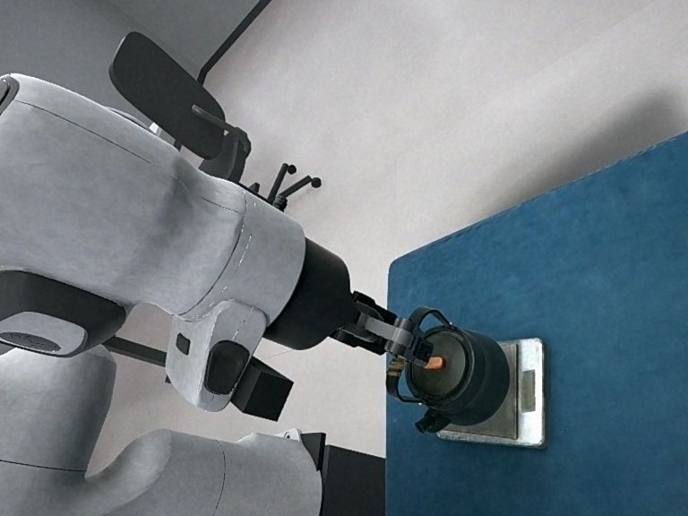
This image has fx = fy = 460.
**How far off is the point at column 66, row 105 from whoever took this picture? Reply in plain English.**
The range from the camera to the point at column 66, row 105 is 207 millimetres.

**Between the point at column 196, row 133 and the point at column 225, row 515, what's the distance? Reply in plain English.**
In the real scene, the point at column 196, row 133 and the point at column 225, row 515 are separated by 1827 millimetres, point to point.

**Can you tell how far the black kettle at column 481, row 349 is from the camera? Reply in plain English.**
The black kettle at column 481, row 349 sits 426 millimetres from the camera.

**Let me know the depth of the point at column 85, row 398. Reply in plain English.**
The point at column 85, row 398 has a depth from the camera of 454 millimetres.

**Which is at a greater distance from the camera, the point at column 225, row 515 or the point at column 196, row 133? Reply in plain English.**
Given the point at column 225, row 515 and the point at column 196, row 133, the farther one from the lens is the point at column 196, row 133.

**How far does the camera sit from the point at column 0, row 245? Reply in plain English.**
The scene depth at the point at column 0, row 245 is 212 millimetres.

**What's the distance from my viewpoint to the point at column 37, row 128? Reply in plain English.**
The camera is separated from the point at column 37, row 128 by 194 millimetres.

